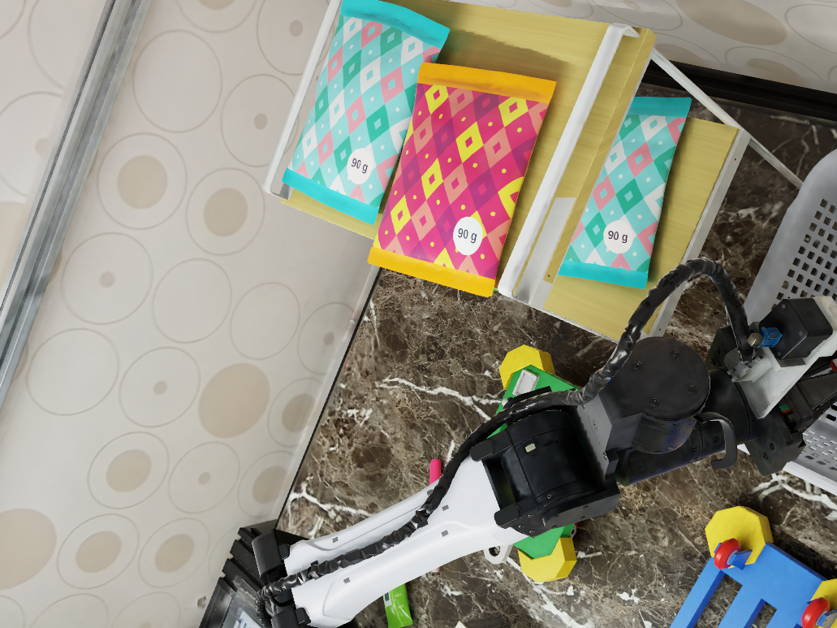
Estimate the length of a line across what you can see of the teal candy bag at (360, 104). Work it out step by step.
True size ≈ 16.8 cm
Endpoints: (322, 202), (400, 5)
Size in pixels = √((400 − 322)² + (202 − 5)²) = 212 px
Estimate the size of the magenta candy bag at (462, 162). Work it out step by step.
True size ≈ 15.8 cm
Endpoints: (429, 280), (489, 70)
Size in pixels = √((489 − 429)² + (280 − 70)²) = 218 px
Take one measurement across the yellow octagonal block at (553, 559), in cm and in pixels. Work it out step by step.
True size ≈ 5.6 cm
Endpoints: (522, 569), (575, 553)
Size in pixels = √((575 − 522)² + (569 − 553)²) = 55 px
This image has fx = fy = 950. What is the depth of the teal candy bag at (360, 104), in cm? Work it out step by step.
Distance from the camera = focal length × true size / size in pixels = 950 × 16.8 / 212 = 75.3 cm
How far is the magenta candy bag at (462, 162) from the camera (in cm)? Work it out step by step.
Distance from the camera = focal length × true size / size in pixels = 950 × 15.8 / 218 = 68.9 cm
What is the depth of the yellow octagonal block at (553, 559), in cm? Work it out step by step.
Distance from the camera = focal length × true size / size in pixels = 950 × 5.6 / 55 = 96.7 cm
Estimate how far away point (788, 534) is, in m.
0.85
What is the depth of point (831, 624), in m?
0.79
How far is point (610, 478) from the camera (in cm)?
66.1
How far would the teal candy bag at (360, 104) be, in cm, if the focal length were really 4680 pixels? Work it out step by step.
Distance from the camera = focal length × true size / size in pixels = 4680 × 16.8 / 212 = 370.9 cm
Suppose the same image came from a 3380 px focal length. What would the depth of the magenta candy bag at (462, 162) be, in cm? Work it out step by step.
Distance from the camera = focal length × true size / size in pixels = 3380 × 15.8 / 218 = 245.0 cm
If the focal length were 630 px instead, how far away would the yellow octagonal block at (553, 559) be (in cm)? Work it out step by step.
Distance from the camera = focal length × true size / size in pixels = 630 × 5.6 / 55 = 64.1 cm
